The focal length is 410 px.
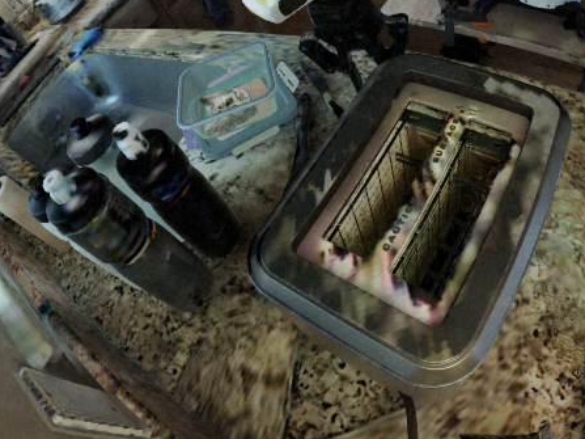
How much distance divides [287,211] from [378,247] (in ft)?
0.234

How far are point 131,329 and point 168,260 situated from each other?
0.175 meters

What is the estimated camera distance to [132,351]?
19.63 inches

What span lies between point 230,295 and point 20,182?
647 millimetres

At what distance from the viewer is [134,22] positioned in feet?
4.435

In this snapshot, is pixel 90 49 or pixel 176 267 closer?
pixel 176 267

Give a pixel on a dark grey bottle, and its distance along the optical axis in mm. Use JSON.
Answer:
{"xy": [102, 239], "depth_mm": 340}

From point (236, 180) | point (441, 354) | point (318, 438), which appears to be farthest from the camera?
point (236, 180)

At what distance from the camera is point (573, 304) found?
0.366 metres

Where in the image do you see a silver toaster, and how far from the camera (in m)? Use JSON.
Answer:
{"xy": [474, 171], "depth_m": 0.366}

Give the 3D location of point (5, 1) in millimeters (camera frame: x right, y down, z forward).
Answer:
(-1285, -996, 1324)

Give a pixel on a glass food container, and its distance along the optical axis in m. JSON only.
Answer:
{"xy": [238, 67], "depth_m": 0.666}

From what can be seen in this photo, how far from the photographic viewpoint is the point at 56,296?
1.698 feet

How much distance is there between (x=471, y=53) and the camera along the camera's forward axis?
77.4 centimetres

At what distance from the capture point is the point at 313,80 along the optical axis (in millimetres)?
646

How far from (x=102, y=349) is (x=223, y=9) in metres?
1.670

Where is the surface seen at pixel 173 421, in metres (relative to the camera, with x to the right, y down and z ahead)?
(-0.116, 0.208, 0.366)

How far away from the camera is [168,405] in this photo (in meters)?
0.408

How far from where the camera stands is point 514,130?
0.281 m

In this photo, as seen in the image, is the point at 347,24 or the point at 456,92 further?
the point at 347,24
